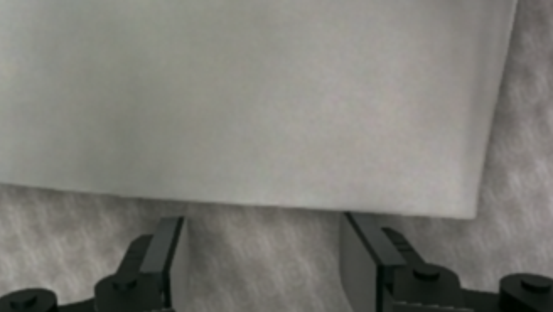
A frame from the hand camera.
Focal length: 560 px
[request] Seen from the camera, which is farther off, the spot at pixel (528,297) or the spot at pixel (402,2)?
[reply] the spot at pixel (402,2)
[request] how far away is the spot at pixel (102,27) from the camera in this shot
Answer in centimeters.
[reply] 13.8 centimeters
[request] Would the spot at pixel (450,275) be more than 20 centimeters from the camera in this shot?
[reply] no
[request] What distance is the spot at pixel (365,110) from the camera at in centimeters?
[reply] 14.7 centimeters
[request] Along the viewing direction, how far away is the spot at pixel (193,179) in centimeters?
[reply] 14.6 centimeters
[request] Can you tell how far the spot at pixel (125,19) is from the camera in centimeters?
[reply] 13.8 centimeters
